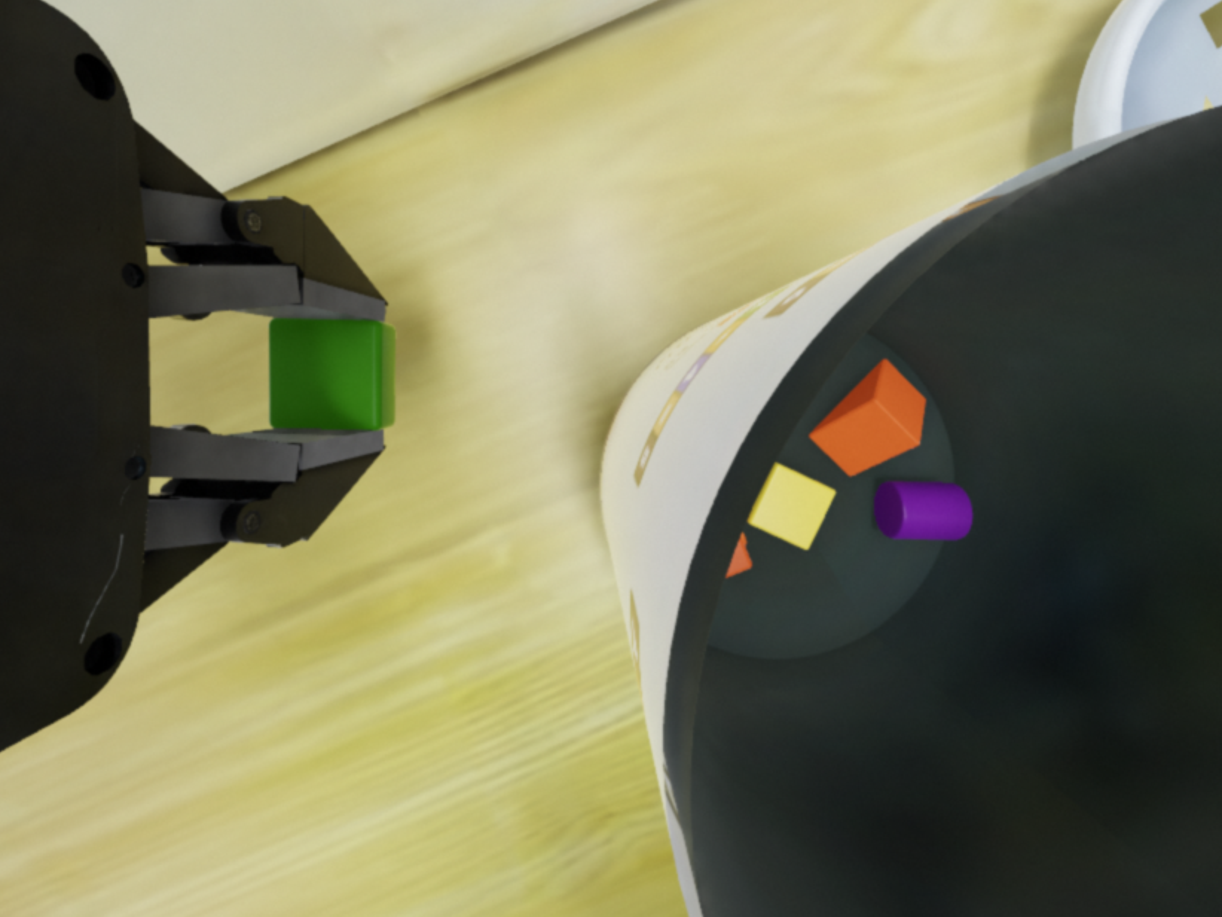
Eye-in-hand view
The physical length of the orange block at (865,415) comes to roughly 5.5 centimeters.
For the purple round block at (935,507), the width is 2.7 centimeters.
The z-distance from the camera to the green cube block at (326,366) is 15.3 centimeters.
